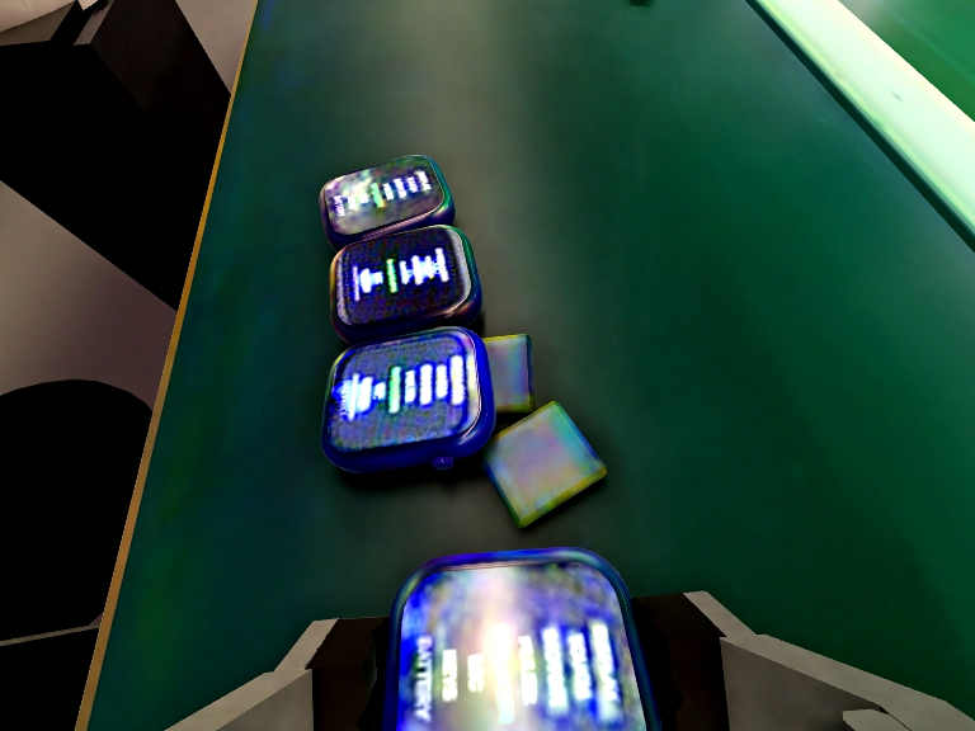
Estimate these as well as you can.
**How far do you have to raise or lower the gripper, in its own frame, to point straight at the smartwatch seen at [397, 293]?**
3.3in up

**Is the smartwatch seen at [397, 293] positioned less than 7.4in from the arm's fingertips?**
yes

